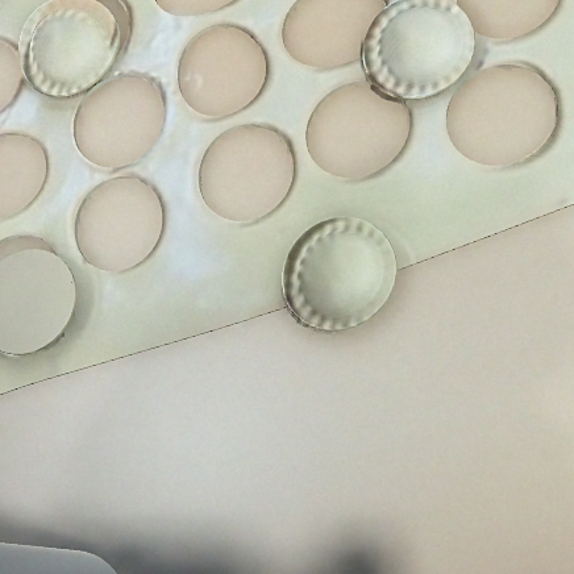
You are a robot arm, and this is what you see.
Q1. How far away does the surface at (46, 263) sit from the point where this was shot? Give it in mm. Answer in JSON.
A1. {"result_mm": 423}

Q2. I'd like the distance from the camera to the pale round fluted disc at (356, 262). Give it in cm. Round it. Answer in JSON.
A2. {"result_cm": 39}

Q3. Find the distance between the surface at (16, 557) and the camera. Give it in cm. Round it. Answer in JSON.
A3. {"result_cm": 27}

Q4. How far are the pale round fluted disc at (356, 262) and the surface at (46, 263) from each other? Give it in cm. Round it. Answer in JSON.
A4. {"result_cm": 13}

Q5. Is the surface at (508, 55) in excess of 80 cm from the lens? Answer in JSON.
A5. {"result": false}

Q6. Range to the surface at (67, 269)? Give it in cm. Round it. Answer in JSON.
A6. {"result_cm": 42}

